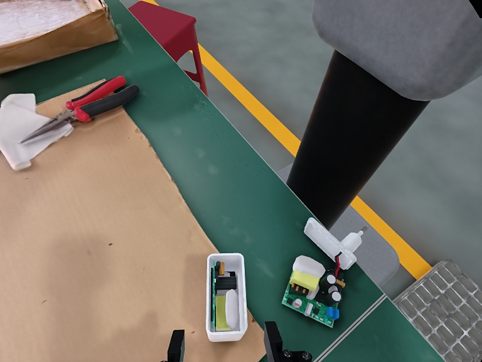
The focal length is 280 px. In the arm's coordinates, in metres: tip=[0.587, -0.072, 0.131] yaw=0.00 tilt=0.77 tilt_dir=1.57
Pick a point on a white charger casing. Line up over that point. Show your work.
White charger casing: at (221, 303)
Where the gripper would land: (223, 346)
Error right in the picture ≈ -0.001 m
Error up in the picture ≈ 0.027 m
Picture right, in the arm's axes = (cos(yaw), sin(yaw)) = (cos(0.00), sin(0.00)) = (1.000, 0.000)
Picture up, in the arm's axes = (-sin(yaw), cos(yaw)) = (0.000, 1.000)
Move = error right * picture right + error up * picture up = -0.001 * (1.000, 0.000) + 0.027 * (0.000, 1.000) = (-0.001, 0.027) m
New position = tip + move = (0.587, -0.072) + (-0.001, 0.027) = (0.586, -0.045) m
Length of the move = sqrt((-0.001)^2 + 0.027^2) = 0.027 m
Lined up to begin with (within 0.02 m)? 0.027 >= 0.02, so no
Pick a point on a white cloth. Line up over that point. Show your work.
White cloth: at (13, 118)
Where the gripper would land: (223, 346)
Error right in the picture ≈ -0.269 m
Error up in the picture ≈ 0.270 m
Picture right, in the arm's axes = (cos(yaw), sin(yaw)) = (cos(0.00), sin(0.00)) = (1.000, 0.000)
Picture up, in the arm's axes = (-sin(yaw), cos(yaw)) = (0.000, 1.000)
Move = error right * picture right + error up * picture up = -0.269 * (1.000, 0.000) + 0.270 * (0.000, 1.000) = (-0.269, 0.270) m
New position = tip + move = (0.587, -0.072) + (-0.269, 0.270) = (0.318, 0.198) m
Length of the move = sqrt((-0.269)^2 + 0.270^2) = 0.381 m
Lined up to begin with (within 0.02 m)? 0.381 >= 0.02, so no
